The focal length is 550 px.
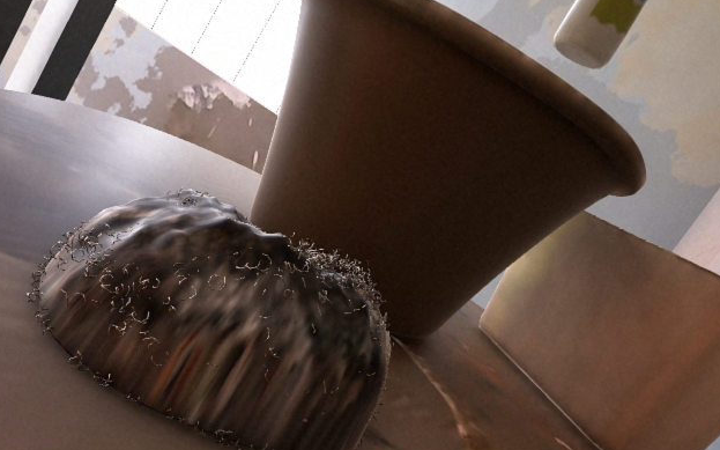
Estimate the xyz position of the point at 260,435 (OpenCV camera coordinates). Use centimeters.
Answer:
(-2.9, 6.1, 16.0)

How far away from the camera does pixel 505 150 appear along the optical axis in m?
0.276

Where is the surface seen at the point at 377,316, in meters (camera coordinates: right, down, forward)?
(0.006, 0.031, 0.185)

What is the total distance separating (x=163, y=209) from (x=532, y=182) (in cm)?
18.9

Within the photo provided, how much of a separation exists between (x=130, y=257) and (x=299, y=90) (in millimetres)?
184

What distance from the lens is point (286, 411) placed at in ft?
0.526

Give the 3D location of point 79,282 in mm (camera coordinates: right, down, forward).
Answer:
(-81, 17, 158)

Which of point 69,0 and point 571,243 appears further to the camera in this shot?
point 69,0

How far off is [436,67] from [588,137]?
0.277ft

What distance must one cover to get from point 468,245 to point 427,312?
53 millimetres

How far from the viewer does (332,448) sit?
0.173m

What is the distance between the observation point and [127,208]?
0.184 metres

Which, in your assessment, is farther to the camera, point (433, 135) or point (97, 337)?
point (433, 135)

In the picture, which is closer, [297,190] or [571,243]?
[297,190]

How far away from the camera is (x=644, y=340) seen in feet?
1.194

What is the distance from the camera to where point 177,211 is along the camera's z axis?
0.178 m

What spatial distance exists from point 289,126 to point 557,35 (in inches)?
9.27

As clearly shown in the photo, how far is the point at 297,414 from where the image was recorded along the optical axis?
162mm

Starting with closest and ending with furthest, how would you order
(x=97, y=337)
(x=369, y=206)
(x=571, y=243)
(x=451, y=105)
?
1. (x=97, y=337)
2. (x=451, y=105)
3. (x=369, y=206)
4. (x=571, y=243)

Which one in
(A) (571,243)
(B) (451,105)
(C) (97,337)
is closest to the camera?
(C) (97,337)

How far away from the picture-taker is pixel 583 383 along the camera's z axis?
1.280 ft

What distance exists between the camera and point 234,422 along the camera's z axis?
0.513ft

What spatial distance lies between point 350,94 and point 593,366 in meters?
0.257
